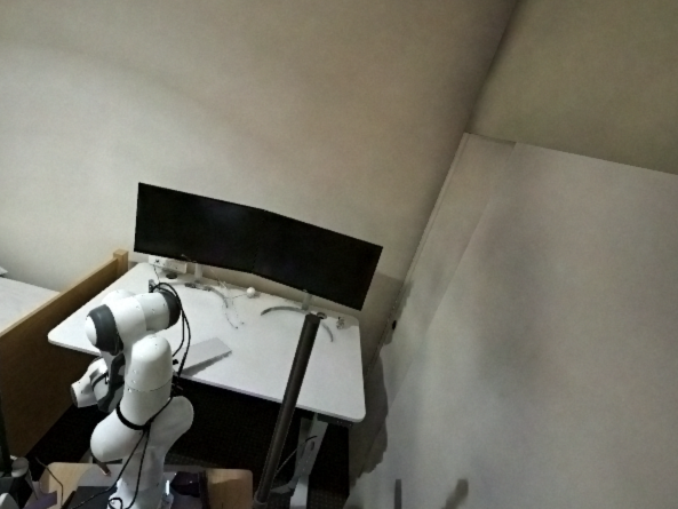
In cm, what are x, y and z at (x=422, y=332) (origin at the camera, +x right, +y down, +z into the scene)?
(37.4, 35.6, 161.4)

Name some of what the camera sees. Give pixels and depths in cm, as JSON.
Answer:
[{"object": "white keyboard", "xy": [215, 351], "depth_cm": 144.6}, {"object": "monitor", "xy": [314, 251], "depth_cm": 169.3}]

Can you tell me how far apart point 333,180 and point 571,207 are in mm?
1118

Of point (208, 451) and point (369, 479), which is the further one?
point (208, 451)

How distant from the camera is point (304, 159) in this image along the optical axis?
1.71 metres

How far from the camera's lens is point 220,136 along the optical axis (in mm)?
1665

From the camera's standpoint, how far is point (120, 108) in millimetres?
1605

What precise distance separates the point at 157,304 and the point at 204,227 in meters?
0.90

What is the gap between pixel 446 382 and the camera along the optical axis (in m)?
1.18

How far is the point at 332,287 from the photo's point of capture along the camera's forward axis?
5.722 feet

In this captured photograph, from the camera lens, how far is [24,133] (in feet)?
5.41

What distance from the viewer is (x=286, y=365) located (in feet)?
5.02

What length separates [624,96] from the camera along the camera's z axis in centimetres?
78.8

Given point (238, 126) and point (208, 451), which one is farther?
point (208, 451)

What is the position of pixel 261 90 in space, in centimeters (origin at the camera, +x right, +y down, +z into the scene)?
(-38.2, -79.0, 158.2)

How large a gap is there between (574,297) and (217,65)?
164.8 cm

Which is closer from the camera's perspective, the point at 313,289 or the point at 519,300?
the point at 519,300

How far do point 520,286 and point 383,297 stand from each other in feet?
3.72
